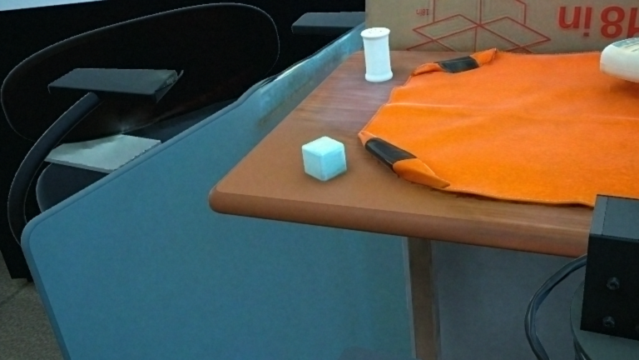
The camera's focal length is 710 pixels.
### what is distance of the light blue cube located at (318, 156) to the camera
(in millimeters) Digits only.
545

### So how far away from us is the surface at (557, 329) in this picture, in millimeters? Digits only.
917

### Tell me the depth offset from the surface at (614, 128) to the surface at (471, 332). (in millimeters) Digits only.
410

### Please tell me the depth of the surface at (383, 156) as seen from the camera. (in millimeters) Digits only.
556

